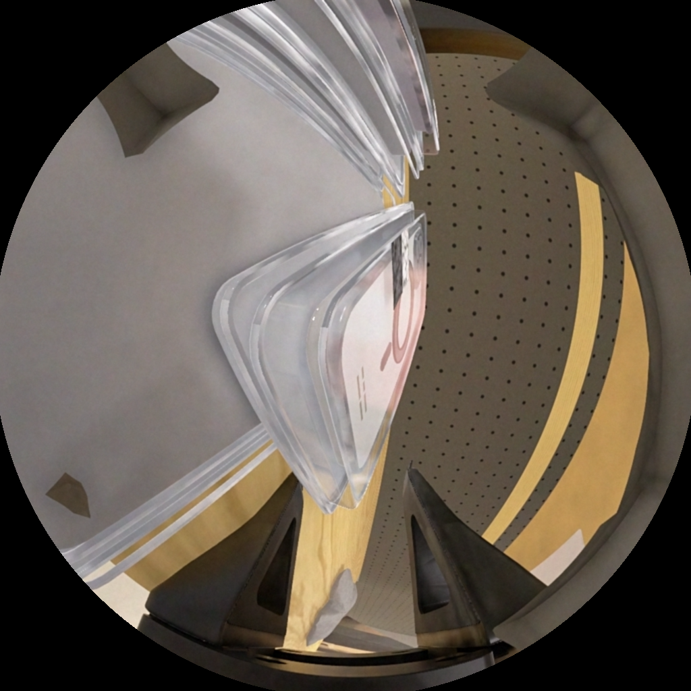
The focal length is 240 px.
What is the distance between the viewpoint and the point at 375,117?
0.216 feet

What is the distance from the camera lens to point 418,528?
2.81 inches

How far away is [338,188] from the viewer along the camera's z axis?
0.213 ft

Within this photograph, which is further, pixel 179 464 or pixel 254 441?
pixel 254 441

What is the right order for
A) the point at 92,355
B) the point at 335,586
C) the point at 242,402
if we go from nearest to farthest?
the point at 92,355
the point at 242,402
the point at 335,586

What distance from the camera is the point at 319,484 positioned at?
0.235 feet

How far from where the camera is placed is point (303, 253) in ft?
0.17

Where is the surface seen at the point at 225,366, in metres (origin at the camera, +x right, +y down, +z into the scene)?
(-0.021, 0.004, 0.039)

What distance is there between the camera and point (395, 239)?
73 millimetres

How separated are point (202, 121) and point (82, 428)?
4.6 centimetres

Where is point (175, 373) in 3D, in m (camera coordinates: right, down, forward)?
(-0.025, 0.004, 0.030)

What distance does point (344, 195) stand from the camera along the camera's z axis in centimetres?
6.9

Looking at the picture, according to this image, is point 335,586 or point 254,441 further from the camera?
point 335,586

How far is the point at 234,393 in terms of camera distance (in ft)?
0.14

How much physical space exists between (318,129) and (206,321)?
0.08m

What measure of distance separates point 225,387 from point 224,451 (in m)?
0.02

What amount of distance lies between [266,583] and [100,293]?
0.10m
